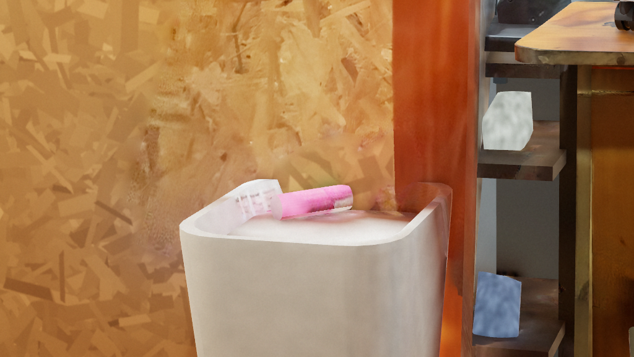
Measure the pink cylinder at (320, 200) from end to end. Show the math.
True size: about 10.4 cm
Edges: (270, 208), (352, 195)
Size in pixels = sqrt((352 - 270)^2 + (208 - 195)^2) = 83 px
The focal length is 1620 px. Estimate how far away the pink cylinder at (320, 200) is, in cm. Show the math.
Distance from the camera = focal length * true size / size in pixels = 1620 * 10.4 / 83 = 203.0 cm
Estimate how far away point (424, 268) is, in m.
1.829
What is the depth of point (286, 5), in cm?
196.7
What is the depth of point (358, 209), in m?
2.008
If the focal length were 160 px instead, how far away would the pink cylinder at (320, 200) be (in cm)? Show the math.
Distance from the camera = focal length * true size / size in pixels = 160 * 10.4 / 83 = 20.0 cm
